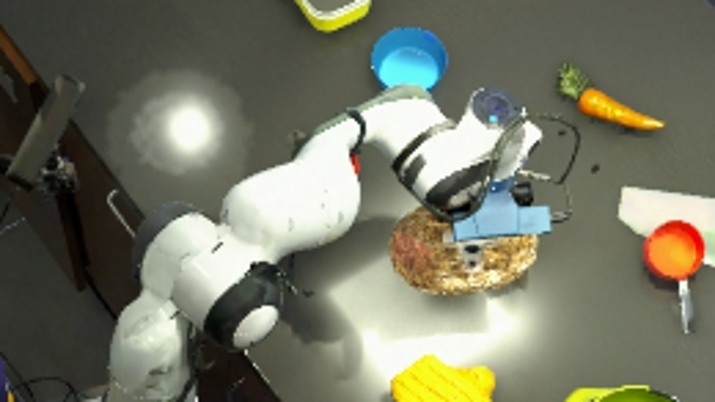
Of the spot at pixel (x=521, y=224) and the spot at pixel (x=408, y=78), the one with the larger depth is the spot at pixel (x=408, y=78).
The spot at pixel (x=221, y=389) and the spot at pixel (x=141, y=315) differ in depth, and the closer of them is the spot at pixel (x=141, y=315).
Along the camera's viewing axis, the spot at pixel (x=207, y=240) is 2.83 metres out.
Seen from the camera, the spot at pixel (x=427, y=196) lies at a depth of 3.04 metres.
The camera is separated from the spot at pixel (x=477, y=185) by 3.05 metres.
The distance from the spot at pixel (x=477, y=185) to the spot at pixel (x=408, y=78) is 0.63 metres.
